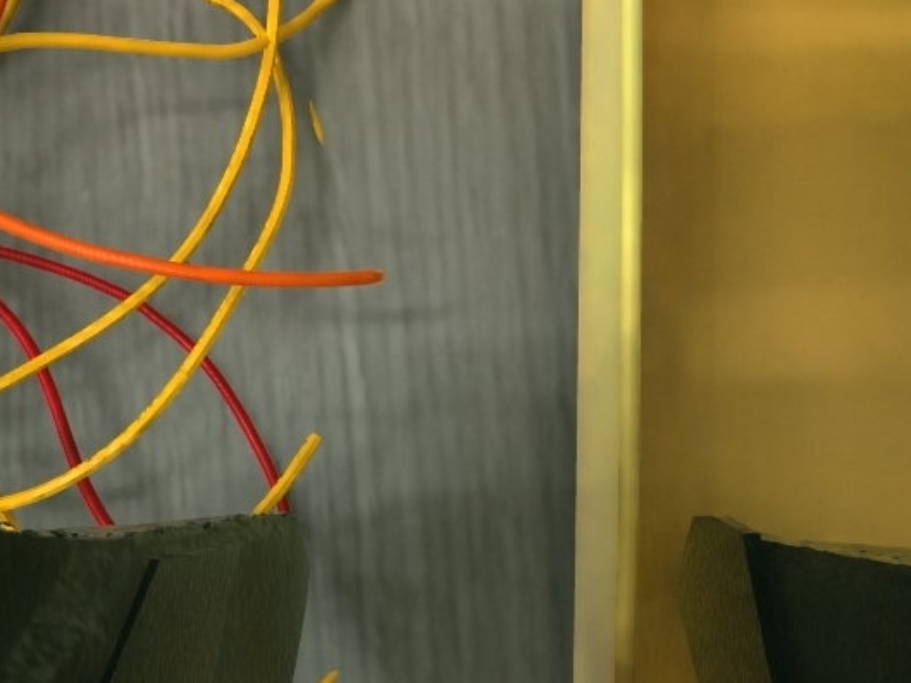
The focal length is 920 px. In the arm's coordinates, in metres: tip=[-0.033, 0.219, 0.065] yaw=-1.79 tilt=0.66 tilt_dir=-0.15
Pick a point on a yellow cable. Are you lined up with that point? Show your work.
Yellow cable: at (298, 23)
Spot straight below the gripper: (513, 501)
Gap right in the image ≈ -0.031 m
Gap up in the image ≈ 0.069 m
Image right, in the arm's axes = (cos(yaw), sin(yaw)) = (cos(-1.79), sin(-1.79)) = (-0.217, -0.976)
Image up, in the arm's axes = (-sin(yaw), cos(yaw)) = (0.976, -0.217)
Move = gap right × image right + gap up × image up = -0.031 × (-0.217, -0.976) + 0.069 × (0.976, -0.217) = (0.074, 0.015) m
New position = tip + move = (-0.033, 0.219) + (0.074, 0.015) = (0.041, 0.234) m
Distance to move = √(0.074² + 0.015²) = 0.076 m
Lined up (within 0.02 m)? 0.076 ≥ 0.02, so no
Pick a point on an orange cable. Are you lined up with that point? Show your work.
Orange cable: at (62, 245)
Spot straight below the gripper: (513, 501)
Gap right in the image ≈ -0.050 m
Gap up in the image ≈ 0.031 m
Image right, in the arm's axes = (cos(yaw), sin(yaw)) = (cos(-1.79), sin(-1.79)) = (-0.217, -0.976)
Image up, in the arm's axes = (-sin(yaw), cos(yaw)) = (0.976, -0.217)
Move = gap right × image right + gap up × image up = -0.050 × (-0.217, -0.976) + 0.031 × (0.976, -0.217) = (0.041, 0.042) m
New position = tip + move = (-0.033, 0.219) + (0.041, 0.042) = (0.008, 0.261) m
Distance to move = √(0.041² + 0.042²) = 0.059 m
Lined up (within 0.02 m)? 0.059 ≥ 0.02, so no
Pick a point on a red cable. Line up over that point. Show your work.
Red cable: at (123, 293)
Spot straight below the gripper: (513, 501)
Gap right in the image ≈ -0.059 m
Gap up in the image ≈ 0.031 m
Image right, in the arm's axes = (cos(yaw), sin(yaw)) = (cos(-1.79), sin(-1.79)) = (-0.217, -0.976)
Image up, in the arm's axes = (-sin(yaw), cos(yaw)) = (0.976, -0.217)
Move = gap right × image right + gap up × image up = -0.059 × (-0.217, -0.976) + 0.031 × (0.976, -0.217) = (0.043, 0.051) m
New position = tip + move = (-0.033, 0.219) + (0.043, 0.051) = (0.010, 0.270) m
Distance to move = √(0.043² + 0.051²) = 0.067 m
Lined up before moving (within 0.02 m)? 0.067 ≥ 0.02, so no
